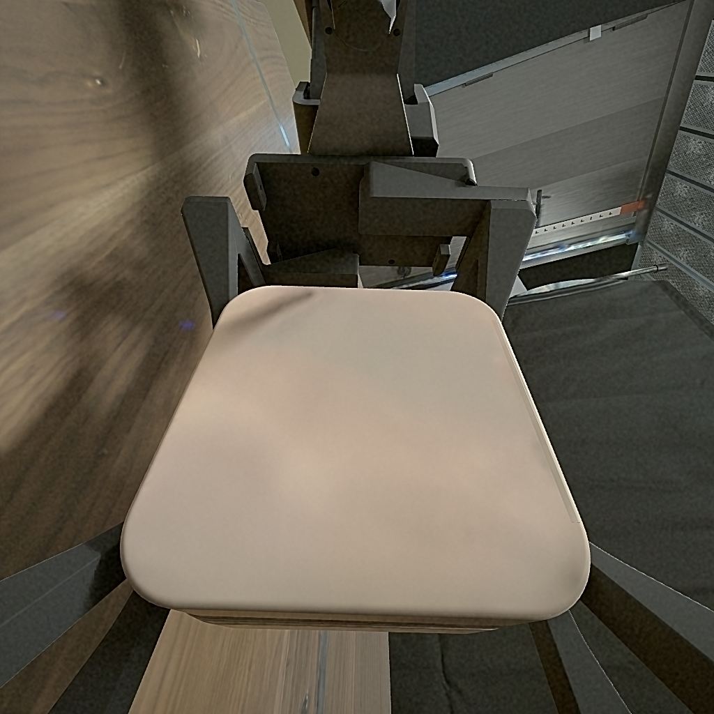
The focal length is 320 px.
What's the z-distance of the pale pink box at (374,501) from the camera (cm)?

7

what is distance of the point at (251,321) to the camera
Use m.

0.11

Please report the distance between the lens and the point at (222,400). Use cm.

9

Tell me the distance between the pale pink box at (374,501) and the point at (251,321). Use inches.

3

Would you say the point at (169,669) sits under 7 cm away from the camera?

no

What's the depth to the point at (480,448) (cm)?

8

